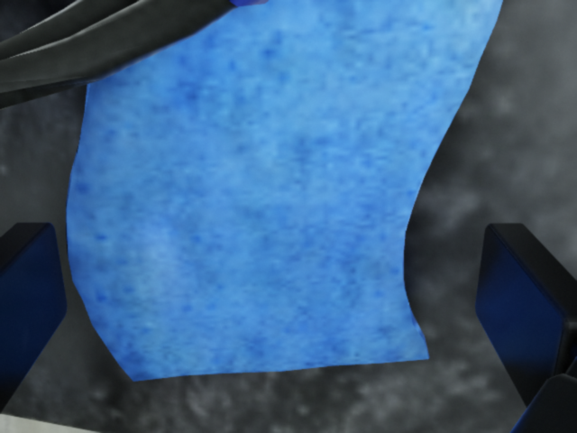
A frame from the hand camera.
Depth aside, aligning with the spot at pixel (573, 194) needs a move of 72 millimeters right and 8 millimeters up.
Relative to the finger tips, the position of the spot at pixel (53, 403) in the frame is lower.
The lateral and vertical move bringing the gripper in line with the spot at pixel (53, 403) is 69 millimeters left and 65 millimeters down.
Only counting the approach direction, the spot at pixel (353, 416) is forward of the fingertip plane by 13 millimeters.
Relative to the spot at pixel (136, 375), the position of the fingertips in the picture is higher.
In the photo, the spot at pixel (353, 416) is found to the right of the gripper.
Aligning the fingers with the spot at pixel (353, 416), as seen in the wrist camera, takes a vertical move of 61 millimeters down.
